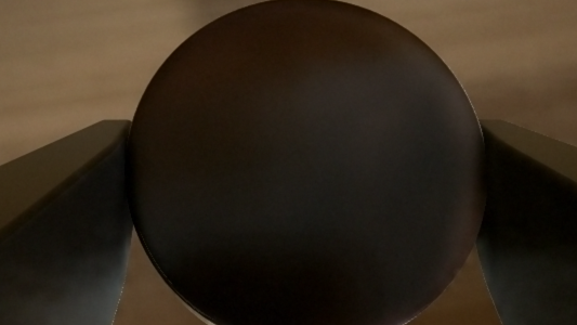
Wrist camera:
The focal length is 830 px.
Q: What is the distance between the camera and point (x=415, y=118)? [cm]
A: 10.2 cm.
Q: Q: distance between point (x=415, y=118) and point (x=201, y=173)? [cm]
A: 2.7 cm.
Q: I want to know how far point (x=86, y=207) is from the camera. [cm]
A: 8.4 cm.
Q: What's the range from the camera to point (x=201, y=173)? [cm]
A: 9.9 cm.
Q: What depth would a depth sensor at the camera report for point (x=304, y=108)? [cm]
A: 10.2 cm.
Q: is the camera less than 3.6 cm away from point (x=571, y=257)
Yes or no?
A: No.
